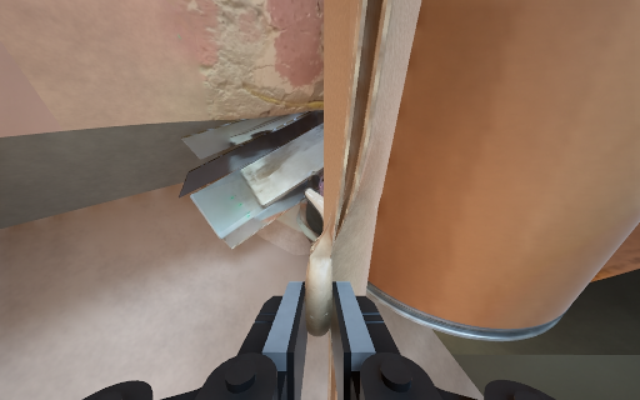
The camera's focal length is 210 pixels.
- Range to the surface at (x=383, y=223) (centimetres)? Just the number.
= 26.5
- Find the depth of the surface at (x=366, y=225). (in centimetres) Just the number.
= 11.6
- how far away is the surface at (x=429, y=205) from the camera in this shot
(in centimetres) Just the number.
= 21.8
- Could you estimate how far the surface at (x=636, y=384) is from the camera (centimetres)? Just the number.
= 100.0
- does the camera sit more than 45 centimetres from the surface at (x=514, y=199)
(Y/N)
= N
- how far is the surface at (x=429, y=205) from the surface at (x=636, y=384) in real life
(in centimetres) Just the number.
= 180.7
